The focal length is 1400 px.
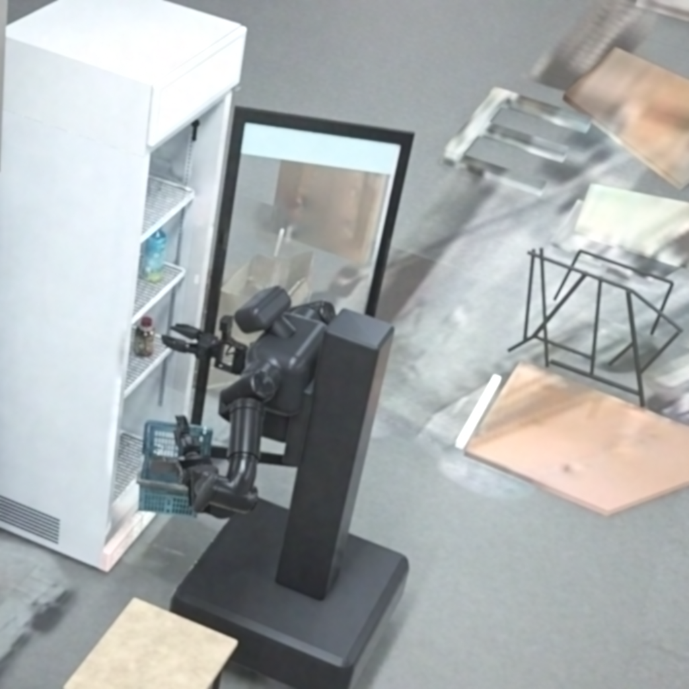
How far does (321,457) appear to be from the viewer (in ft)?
13.043

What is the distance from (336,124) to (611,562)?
1940 mm

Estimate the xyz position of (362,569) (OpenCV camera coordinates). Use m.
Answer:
(0.056, 0.706, 4.391)

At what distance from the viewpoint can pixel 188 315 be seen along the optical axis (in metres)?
4.549

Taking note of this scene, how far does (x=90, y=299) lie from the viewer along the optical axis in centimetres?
399.8

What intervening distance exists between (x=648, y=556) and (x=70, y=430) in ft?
7.101

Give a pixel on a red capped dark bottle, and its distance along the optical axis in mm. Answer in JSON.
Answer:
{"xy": [147, 344], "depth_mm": 4469}

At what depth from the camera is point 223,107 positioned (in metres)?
4.141

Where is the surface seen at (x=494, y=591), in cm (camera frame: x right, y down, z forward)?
(51.2, 84.3, 478.7)

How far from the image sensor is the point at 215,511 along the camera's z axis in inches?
143.53

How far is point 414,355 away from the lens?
592.6cm

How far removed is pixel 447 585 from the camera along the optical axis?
15.655ft

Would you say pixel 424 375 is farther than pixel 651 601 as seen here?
Yes

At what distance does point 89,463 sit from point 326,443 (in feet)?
2.705

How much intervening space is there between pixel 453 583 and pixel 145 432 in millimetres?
1296

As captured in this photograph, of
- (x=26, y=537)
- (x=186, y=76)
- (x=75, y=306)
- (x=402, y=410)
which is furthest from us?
(x=402, y=410)

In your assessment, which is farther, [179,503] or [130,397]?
[130,397]

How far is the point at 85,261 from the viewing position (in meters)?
3.941
